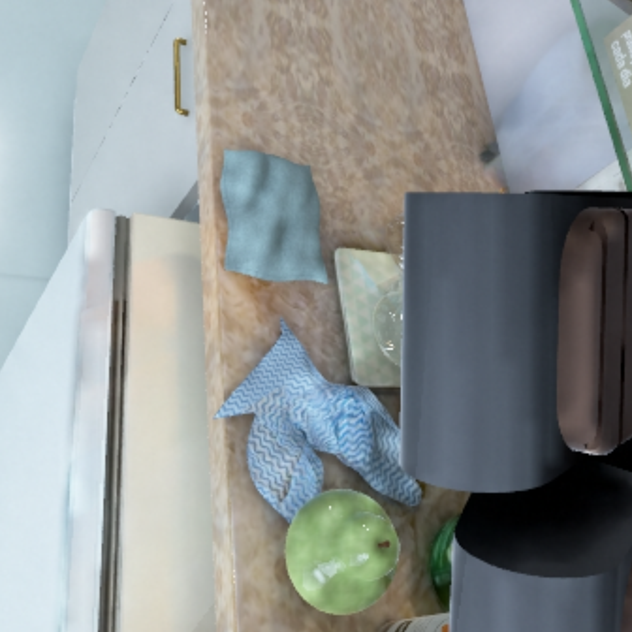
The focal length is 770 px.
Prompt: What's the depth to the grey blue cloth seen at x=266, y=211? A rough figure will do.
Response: 79 cm

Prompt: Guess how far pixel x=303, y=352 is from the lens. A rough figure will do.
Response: 77 cm

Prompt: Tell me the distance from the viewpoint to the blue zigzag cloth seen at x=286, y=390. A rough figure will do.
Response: 74 cm

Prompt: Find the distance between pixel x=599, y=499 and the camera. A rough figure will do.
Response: 6 cm

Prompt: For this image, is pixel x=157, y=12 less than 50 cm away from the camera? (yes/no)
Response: no

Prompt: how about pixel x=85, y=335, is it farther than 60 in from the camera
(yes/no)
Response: no

